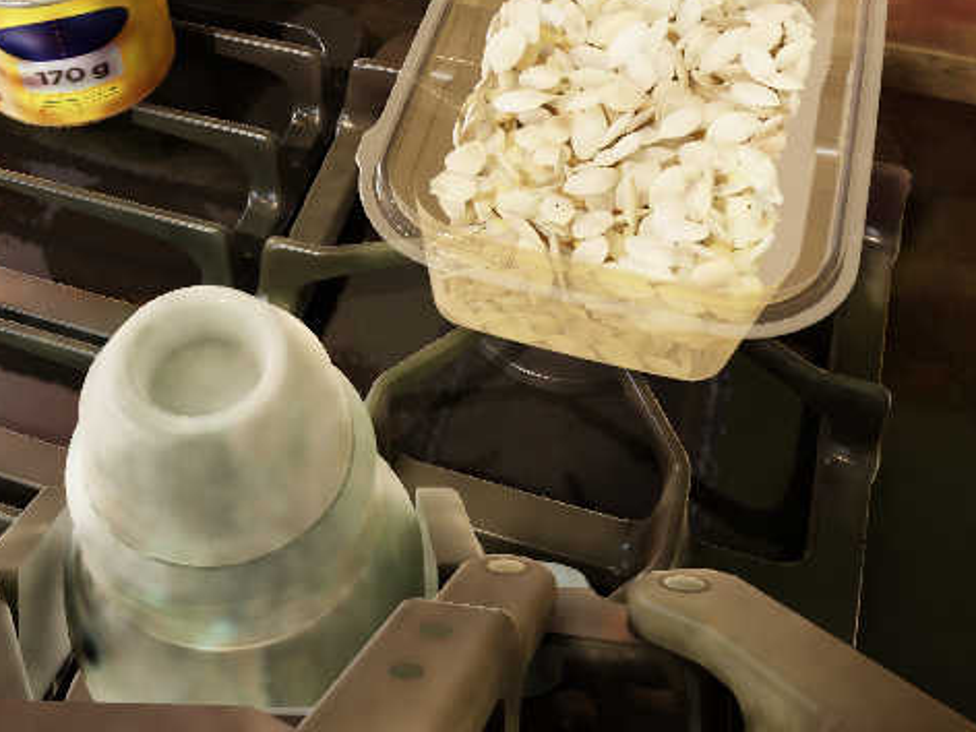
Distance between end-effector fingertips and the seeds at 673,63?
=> Distance from the fingertips to the seeds at 673,63: 11.3 inches.
